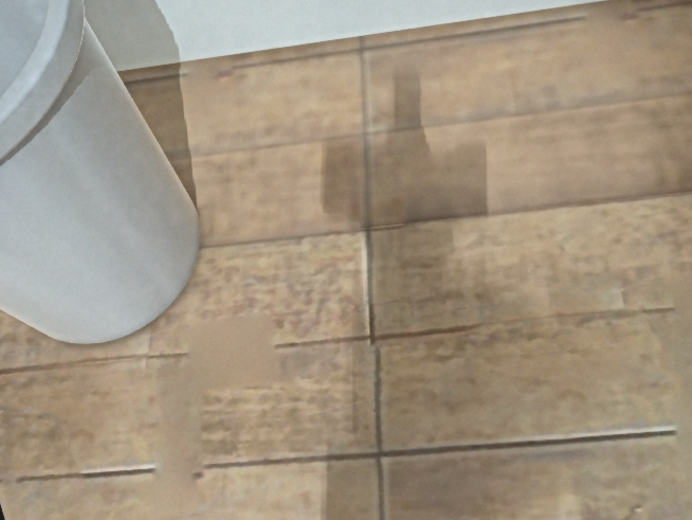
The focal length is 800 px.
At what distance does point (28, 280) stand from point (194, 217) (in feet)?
0.869

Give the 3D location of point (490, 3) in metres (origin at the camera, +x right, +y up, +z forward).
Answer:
(0.202, 0.358, 1.112)

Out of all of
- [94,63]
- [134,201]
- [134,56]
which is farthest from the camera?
[134,56]

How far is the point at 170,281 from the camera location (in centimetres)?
100.9

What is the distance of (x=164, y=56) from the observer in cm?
119.9

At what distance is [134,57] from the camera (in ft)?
3.935

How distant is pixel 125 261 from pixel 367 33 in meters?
0.502

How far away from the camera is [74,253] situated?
83.8cm

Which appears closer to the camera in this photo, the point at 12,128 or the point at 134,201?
the point at 12,128

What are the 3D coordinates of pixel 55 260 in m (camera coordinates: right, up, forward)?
(-0.297, 0.000, 0.829)

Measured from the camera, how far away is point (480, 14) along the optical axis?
3.710 feet

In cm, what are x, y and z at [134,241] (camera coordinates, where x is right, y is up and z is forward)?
(-23.6, 2.0, 90.4)

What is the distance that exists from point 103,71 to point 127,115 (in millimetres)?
64

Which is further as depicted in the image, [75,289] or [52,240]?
[75,289]

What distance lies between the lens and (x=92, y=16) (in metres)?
1.120

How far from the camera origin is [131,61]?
1208 millimetres

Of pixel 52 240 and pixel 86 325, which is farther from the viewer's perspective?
pixel 86 325

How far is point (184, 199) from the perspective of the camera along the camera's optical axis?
1.025m

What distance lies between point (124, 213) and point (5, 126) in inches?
8.64

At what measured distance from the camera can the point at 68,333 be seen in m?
0.991

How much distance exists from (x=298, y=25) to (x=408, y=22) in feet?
0.517

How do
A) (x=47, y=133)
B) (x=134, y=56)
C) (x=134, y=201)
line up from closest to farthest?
1. (x=47, y=133)
2. (x=134, y=201)
3. (x=134, y=56)

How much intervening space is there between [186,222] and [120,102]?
0.737ft
